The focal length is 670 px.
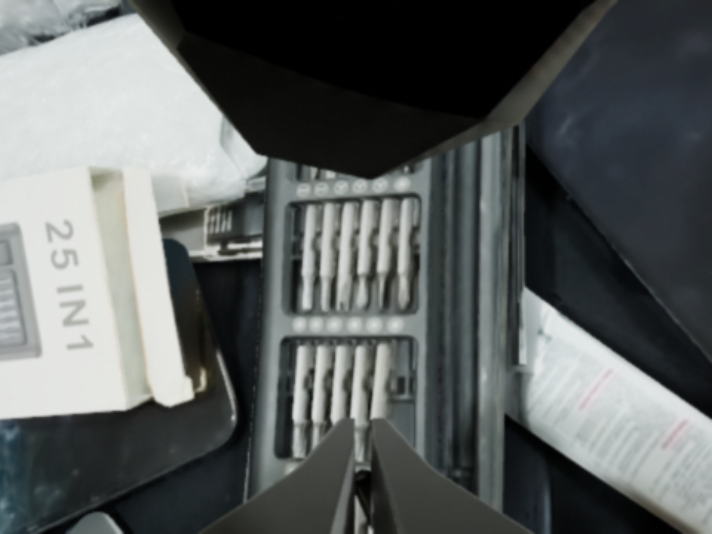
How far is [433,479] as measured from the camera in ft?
0.291

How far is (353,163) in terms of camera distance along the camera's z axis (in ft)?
0.071

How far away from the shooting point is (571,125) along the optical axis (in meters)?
0.174

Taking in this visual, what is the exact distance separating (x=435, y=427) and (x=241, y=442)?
0.212 feet

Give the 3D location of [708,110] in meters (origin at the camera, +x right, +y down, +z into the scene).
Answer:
(0.083, -0.037, 0.157)

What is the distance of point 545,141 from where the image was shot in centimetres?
17.8

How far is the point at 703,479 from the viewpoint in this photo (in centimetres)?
13.6

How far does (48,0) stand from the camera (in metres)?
0.269

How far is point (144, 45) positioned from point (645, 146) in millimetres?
165

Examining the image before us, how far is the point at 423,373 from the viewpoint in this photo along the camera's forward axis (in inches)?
6.17

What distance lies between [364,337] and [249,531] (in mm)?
94

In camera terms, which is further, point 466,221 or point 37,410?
point 37,410

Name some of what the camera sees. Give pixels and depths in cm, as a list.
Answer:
- white screwdriver box (14, 300): 19.5 cm

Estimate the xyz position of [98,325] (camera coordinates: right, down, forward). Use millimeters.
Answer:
(-73, 17, 188)

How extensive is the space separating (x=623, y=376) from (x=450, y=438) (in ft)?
0.141

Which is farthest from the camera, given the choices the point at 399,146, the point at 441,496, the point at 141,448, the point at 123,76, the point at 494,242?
the point at 123,76

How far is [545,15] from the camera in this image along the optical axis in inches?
0.93

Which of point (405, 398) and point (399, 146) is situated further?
point (405, 398)
